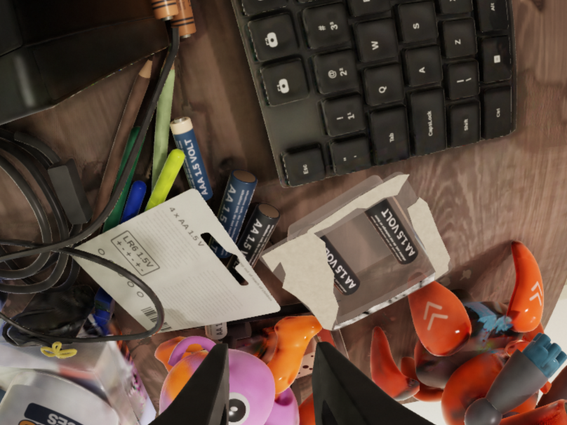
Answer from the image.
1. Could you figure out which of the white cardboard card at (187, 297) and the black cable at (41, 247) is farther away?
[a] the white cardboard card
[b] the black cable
a
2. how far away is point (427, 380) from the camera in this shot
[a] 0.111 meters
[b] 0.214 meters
b
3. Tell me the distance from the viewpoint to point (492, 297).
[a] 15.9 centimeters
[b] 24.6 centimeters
b
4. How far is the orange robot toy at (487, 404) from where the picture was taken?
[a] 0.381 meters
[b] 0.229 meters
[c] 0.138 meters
c
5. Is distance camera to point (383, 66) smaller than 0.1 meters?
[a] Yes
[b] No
b
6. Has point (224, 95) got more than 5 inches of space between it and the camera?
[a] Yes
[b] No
a
